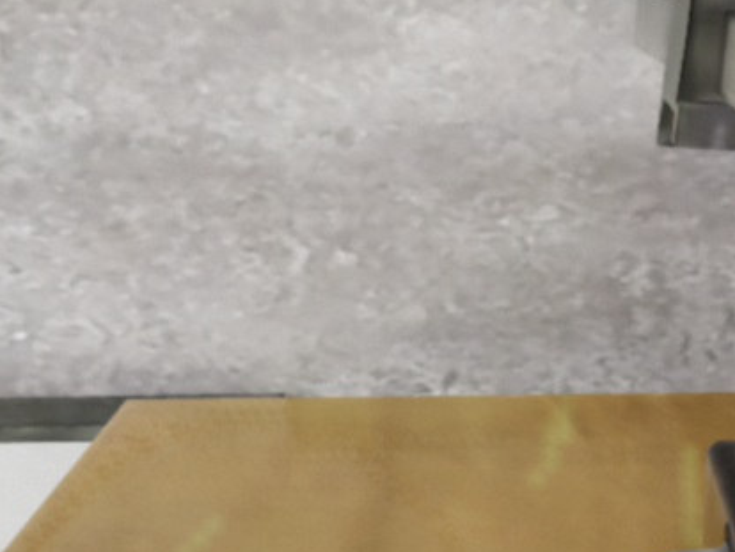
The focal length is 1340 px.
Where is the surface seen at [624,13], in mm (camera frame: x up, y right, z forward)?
(190, 186, 964)

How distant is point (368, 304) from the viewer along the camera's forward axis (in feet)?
3.379

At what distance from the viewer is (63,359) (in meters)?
1.061

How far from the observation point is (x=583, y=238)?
100.4 centimetres

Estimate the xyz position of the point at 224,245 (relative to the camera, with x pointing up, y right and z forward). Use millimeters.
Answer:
(22, -106, 1030)

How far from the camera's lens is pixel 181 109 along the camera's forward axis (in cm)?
100.9

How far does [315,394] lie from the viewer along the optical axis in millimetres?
1050

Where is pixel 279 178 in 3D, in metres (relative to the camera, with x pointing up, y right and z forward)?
(0.072, -0.064, 1.014)

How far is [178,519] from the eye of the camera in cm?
25.1

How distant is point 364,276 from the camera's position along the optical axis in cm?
102.5

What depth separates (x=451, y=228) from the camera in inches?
39.80

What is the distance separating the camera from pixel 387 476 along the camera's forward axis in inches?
10.50
